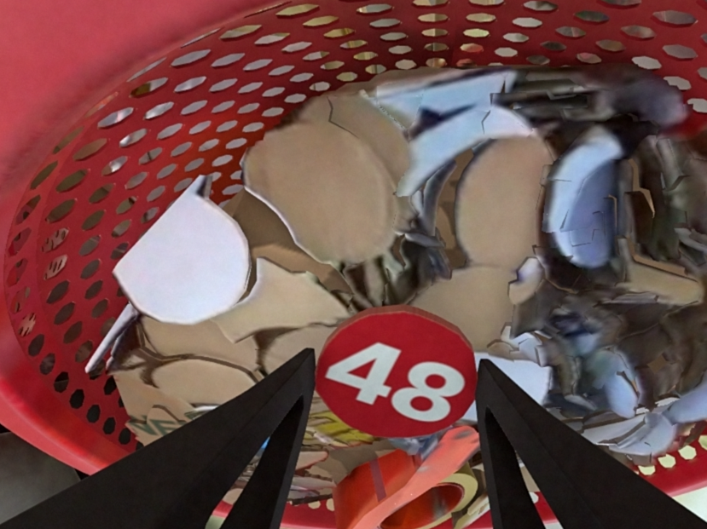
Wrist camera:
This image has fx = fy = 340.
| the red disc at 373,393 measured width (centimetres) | 5 |
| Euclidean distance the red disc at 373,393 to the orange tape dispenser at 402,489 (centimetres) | 15 |
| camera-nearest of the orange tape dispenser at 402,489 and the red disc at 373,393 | red disc |
